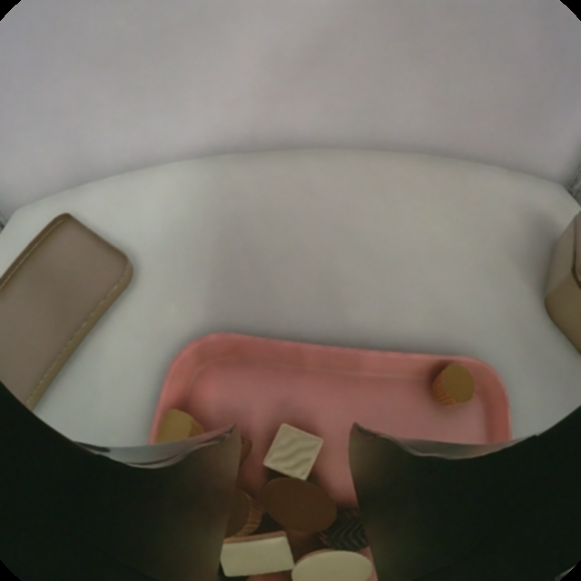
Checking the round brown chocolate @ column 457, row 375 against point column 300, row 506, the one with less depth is point column 300, row 506.
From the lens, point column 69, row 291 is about 0.20 m away.
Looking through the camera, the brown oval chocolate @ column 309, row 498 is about 0.11 m away.
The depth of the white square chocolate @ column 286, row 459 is 0.12 m.
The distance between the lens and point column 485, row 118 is 0.28 m.
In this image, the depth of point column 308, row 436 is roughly 0.13 m.
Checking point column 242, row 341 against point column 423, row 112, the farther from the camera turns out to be point column 423, row 112.
